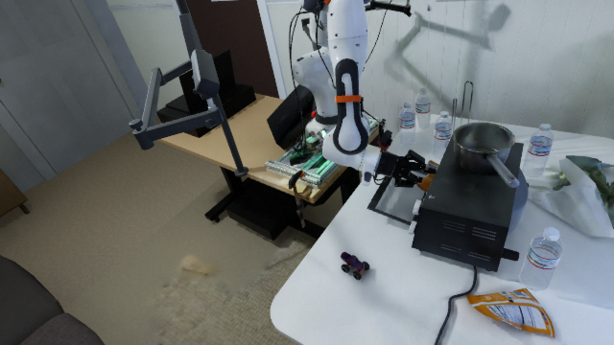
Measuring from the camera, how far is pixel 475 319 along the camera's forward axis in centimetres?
83.8

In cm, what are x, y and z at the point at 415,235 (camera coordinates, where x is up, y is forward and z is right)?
(-17.7, 96.6, 30.7)

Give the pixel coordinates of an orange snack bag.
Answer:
(521,307)

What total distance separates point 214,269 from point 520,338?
5.330ft

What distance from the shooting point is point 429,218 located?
2.960 feet

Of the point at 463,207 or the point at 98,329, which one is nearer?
the point at 463,207

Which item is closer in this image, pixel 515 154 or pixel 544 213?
pixel 515 154

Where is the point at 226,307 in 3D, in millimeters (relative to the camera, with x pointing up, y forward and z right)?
(-713, 1812, -424)

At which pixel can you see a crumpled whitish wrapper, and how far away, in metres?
(588, 201), 0.972 metres

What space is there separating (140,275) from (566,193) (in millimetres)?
2154

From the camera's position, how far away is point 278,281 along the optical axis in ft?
6.197

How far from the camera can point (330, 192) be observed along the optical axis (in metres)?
1.393

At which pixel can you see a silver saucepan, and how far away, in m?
[482, 149], 1.017 m

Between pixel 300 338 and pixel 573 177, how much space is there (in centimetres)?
93.9

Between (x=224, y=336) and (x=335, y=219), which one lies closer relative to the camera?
(x=335, y=219)

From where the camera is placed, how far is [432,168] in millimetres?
1089

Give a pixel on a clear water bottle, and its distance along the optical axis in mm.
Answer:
(404, 129), 1388 mm

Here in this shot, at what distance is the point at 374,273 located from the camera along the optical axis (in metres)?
0.987

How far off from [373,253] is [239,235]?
4.404 feet

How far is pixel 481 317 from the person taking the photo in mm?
839

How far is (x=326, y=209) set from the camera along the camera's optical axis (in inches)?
89.47
